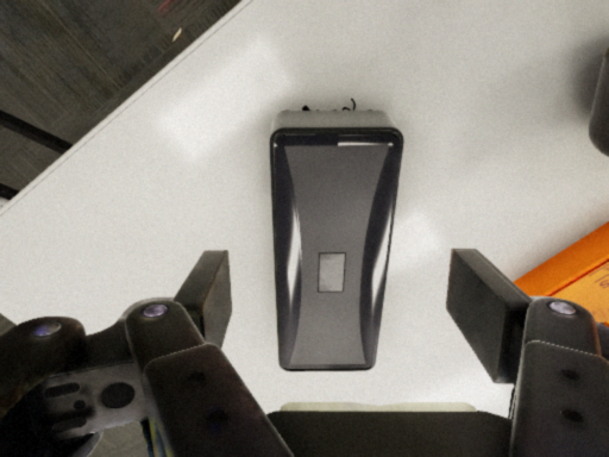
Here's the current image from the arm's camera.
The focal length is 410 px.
What's the z-distance of the dark elongated block seen at [333, 317] from the camera?
A) 333mm
B) 186mm
C) 104mm
B) 186mm
Tell me how far into the scene the point at [130, 164] sits, measured from the camera.
A) 288mm
B) 179mm
C) 69mm
D) 111mm
B) 179mm
In three-dimensional space, how far apart are the point at [208, 290] and the dark elongated block seen at [333, 317]?
A) 97mm
B) 187mm
C) 361mm
D) 696mm
A) 97mm
distance from camera to the point at [419, 302]?
A) 118mm
B) 218mm
B) 218mm
Quick one: the point at [406, 355] or the point at [208, 290], which is farther out from the camera?
A) the point at [406, 355]
B) the point at [208, 290]
A) the point at [406, 355]
I'd like to know which is nearer the camera: the point at [585, 199] or the point at [388, 429].
A) the point at [388, 429]
B) the point at [585, 199]
A) the point at [388, 429]
Can you measure the point at [419, 302] to the point at [388, 429]?
A) 168mm
B) 58mm
C) 34mm
D) 99mm
A) 168mm
Checking: how far is the point at [585, 199] from the point at [424, 330]?
A) 202mm
B) 101mm
B) 101mm
